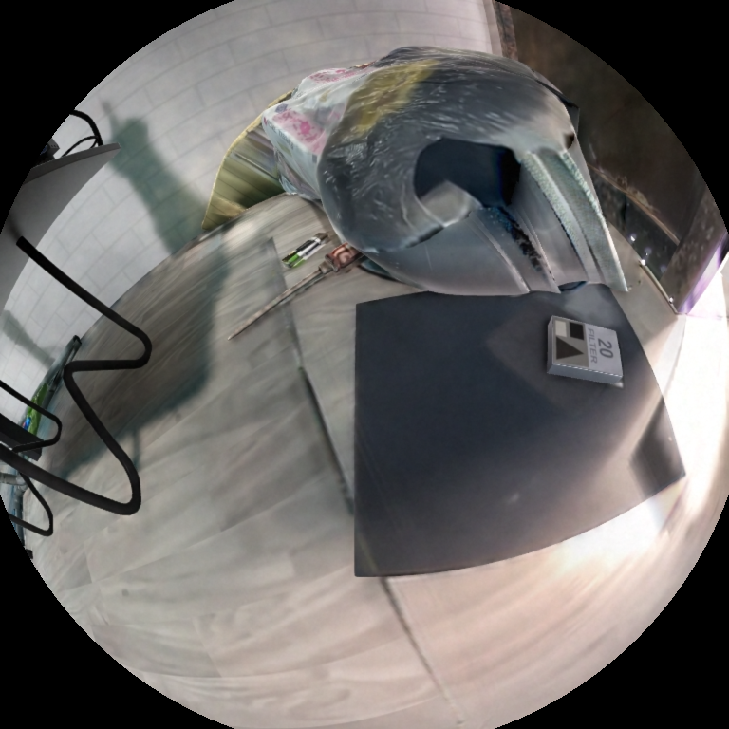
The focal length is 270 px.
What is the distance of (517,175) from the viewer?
5.27 inches

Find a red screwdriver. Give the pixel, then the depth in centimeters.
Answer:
(344, 258), 28.1 centimeters

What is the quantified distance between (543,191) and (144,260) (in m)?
0.84

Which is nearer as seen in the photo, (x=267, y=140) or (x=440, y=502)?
(x=440, y=502)

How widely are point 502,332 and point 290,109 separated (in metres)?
0.38

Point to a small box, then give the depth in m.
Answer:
[584, 361], 0.157 m

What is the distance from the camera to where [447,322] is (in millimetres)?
222

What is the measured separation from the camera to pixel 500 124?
0.11 m

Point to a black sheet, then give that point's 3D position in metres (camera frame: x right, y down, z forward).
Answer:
(449, 498), at (0.054, 0.085, 0.149)

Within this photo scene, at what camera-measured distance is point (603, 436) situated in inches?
5.40

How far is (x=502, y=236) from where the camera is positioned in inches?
6.87

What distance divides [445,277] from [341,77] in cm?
32.2

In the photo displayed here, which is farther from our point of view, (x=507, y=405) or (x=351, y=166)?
(x=351, y=166)

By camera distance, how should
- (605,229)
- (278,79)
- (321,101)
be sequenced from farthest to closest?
(278,79) > (321,101) > (605,229)

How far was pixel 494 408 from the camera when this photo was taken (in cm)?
17.3

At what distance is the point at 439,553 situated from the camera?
131 mm

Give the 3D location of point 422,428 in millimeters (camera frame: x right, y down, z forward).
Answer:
(41, 44, 178)

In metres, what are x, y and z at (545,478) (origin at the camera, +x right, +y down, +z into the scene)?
(0.120, 0.076, 0.138)

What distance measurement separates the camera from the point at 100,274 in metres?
0.45
